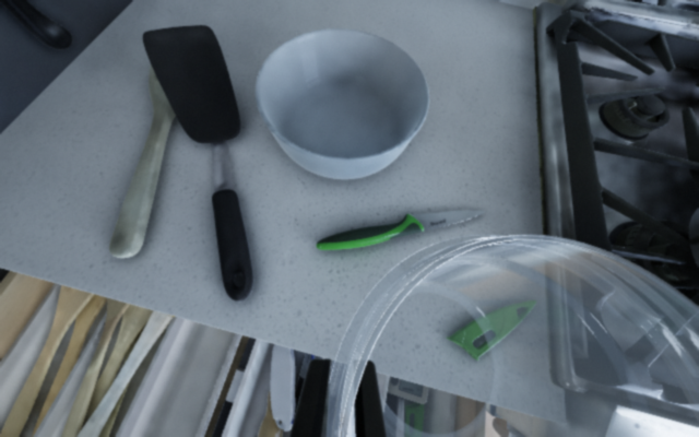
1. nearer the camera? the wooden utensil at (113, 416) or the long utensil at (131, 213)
long utensil
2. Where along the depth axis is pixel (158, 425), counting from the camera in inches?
11.3
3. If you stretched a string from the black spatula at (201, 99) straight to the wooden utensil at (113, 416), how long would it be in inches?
16.9
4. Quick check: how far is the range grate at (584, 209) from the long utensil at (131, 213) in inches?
18.5
